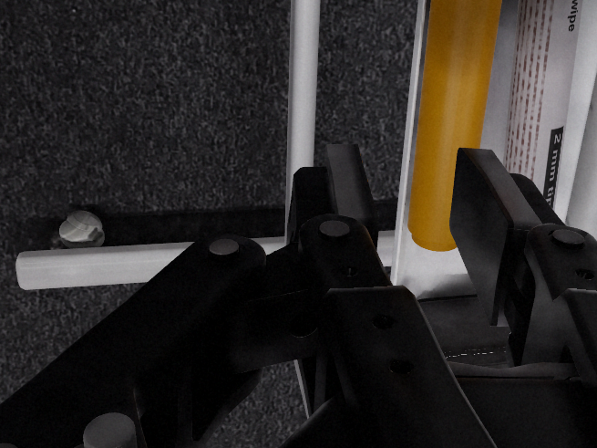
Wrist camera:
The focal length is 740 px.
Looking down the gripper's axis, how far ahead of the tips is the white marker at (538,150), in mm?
59 mm

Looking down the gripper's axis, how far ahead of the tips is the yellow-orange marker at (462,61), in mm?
53 mm

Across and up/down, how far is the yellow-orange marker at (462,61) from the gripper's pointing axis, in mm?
24 mm to the right and 13 mm up

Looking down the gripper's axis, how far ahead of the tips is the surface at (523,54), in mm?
63 mm

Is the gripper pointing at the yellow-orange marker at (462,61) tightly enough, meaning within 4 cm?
yes

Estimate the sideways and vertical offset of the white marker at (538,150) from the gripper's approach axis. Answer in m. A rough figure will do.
0.05 m to the right and 0.02 m down

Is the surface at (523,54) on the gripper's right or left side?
right

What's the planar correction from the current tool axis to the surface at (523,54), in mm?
45 mm to the right and 12 mm up

